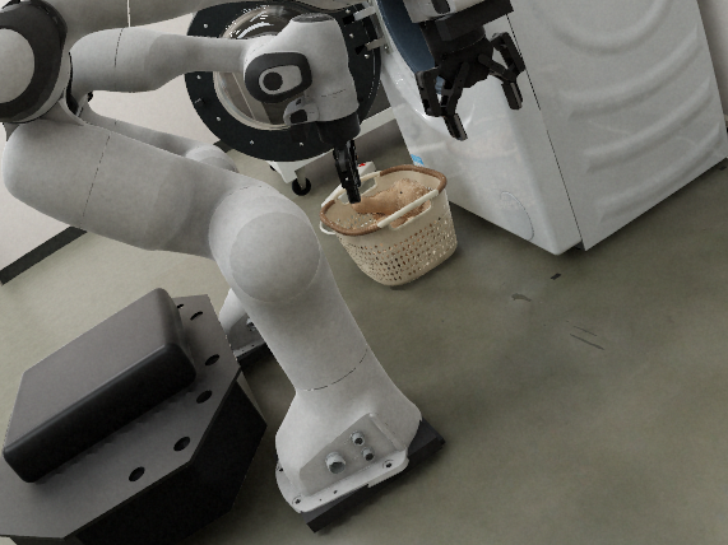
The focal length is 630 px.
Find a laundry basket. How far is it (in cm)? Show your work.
Position in the image: (435, 257)
Endpoints: (348, 252), (446, 193)
Span in the image = √((446 - 348)² + (252 - 193)²) = 114 px
Real span ≈ 23.6 cm
Depth = focal length × real span / span in the image = 630 × 23.6 / 114 = 130.4 cm
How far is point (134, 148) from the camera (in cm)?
58.5
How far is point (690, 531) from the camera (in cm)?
55.5
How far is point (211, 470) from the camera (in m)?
0.737
